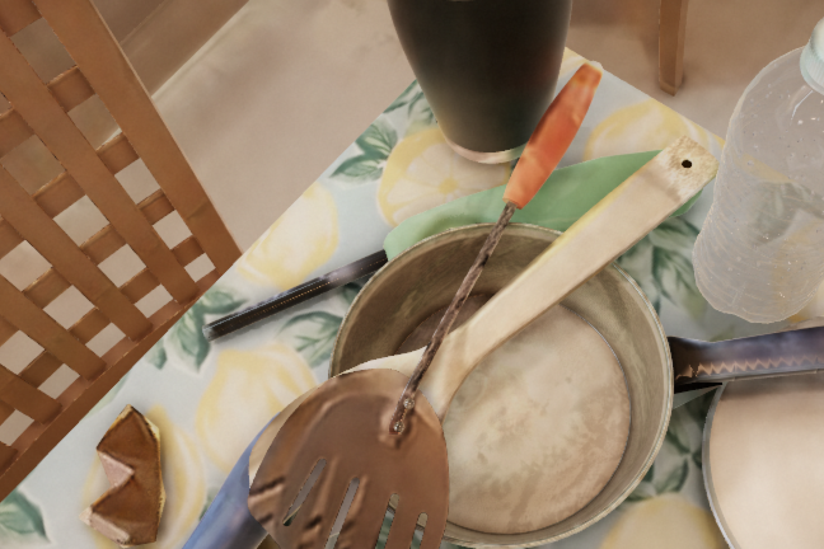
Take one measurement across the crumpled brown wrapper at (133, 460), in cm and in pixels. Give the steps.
Real span ~ 6.6 cm
Edge pixels: (114, 541), (144, 416)
Span in the image = sqrt((144 - 114)**2 + (541 - 416)**2) = 129 px
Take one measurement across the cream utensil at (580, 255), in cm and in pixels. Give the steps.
Real span ~ 18.4 cm
Edge pixels: (426, 397), (701, 146)
Span in the image = sqrt((701 - 426)**2 + (397 - 146)**2) = 372 px
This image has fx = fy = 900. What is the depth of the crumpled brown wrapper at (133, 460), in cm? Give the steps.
Depth = focal length * real span / span in the image = 900 * 6.6 / 129 = 46.0 cm
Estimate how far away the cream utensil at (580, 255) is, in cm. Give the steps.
Depth = focal length * real span / span in the image = 900 * 18.4 / 372 = 44.5 cm
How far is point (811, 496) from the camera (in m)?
0.404
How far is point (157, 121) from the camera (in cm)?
66.1
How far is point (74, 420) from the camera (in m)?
0.799
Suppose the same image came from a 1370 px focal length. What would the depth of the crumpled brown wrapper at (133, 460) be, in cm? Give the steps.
Depth = focal length * real span / span in the image = 1370 * 6.6 / 129 = 70.1 cm
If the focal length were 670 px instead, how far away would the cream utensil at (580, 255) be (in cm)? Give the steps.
Depth = focal length * real span / span in the image = 670 * 18.4 / 372 = 33.1 cm
